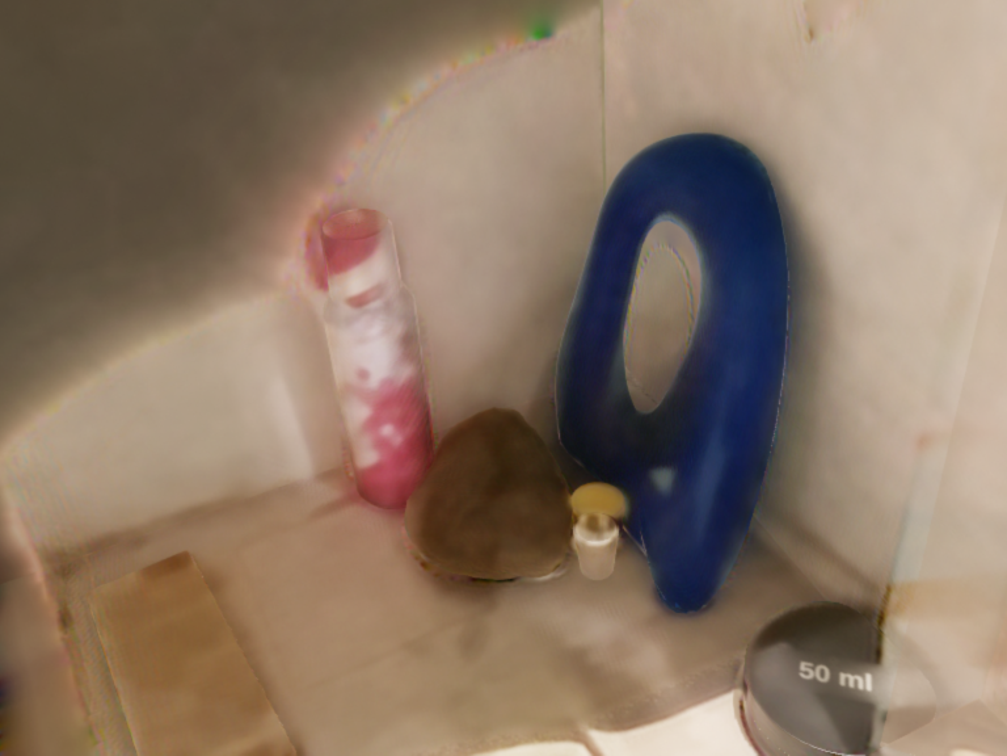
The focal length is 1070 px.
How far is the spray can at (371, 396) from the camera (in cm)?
51.1
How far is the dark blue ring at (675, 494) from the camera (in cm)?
50.0
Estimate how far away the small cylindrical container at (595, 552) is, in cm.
48.8
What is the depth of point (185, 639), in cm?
47.4
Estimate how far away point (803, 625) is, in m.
0.44
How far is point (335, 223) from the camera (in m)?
0.48
